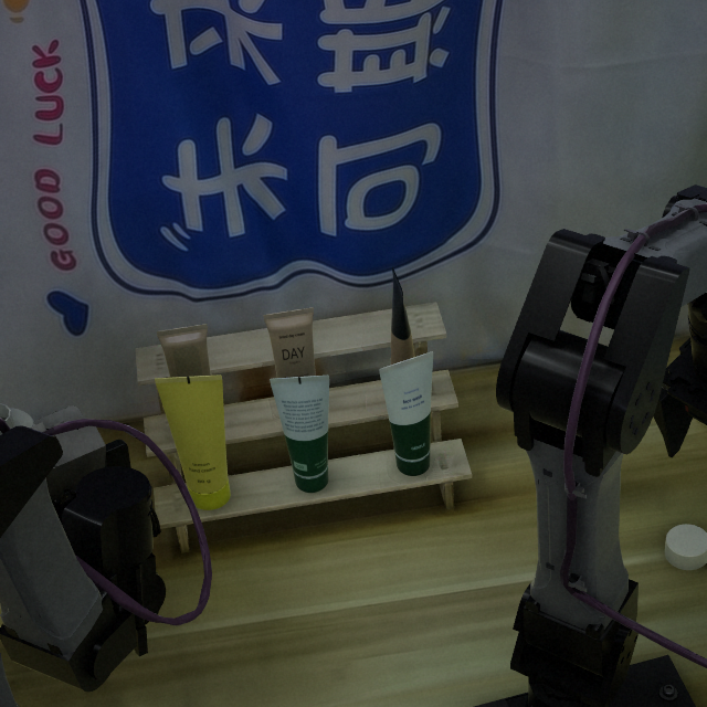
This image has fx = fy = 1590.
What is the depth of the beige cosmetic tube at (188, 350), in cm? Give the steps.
Physical size ≈ 3.9 cm
Endpoints: (163, 353), (207, 349)
Size in pixels = sqrt((207 - 163)^2 + (353 - 349)^2) = 44 px
Depth = focal length * physical size / size in pixels = 1590 * 3.9 / 44 = 140.9 cm
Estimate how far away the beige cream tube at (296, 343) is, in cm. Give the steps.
Physical size ≈ 3.7 cm
Endpoints: (271, 347), (312, 341)
Size in pixels = sqrt((312 - 271)^2 + (347 - 341)^2) = 41 px
Depth = focal length * physical size / size in pixels = 1590 * 3.7 / 41 = 143.5 cm
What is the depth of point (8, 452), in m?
1.020
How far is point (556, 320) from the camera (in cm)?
103.1
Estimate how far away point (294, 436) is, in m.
1.424
